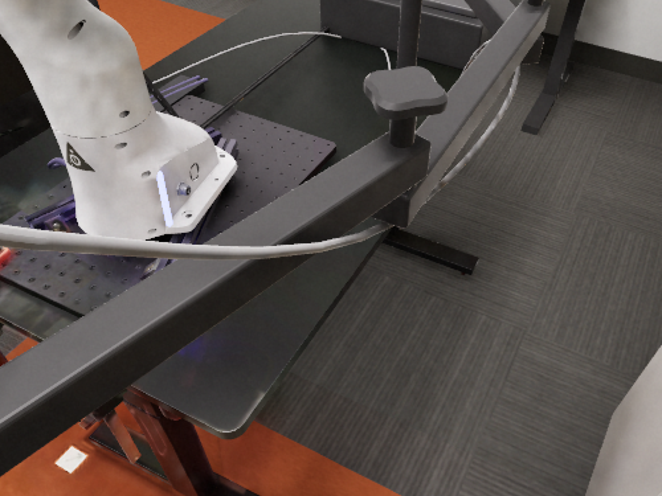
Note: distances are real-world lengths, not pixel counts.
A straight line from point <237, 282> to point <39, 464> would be 1.42 meters long.
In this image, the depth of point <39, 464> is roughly 1.37 meters.
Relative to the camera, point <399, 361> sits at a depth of 1.55 meters.
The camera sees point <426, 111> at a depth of 0.23 meters.
